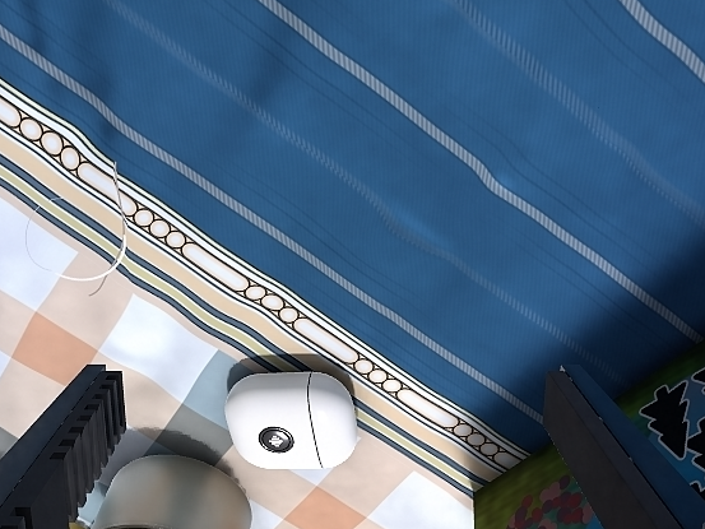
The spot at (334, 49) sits 24.2 centimeters from the camera.
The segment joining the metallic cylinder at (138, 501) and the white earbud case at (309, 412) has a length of 9.3 centimeters.
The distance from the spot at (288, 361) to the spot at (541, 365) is 10.4 centimeters.
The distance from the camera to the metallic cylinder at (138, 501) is 32.9 centimeters.
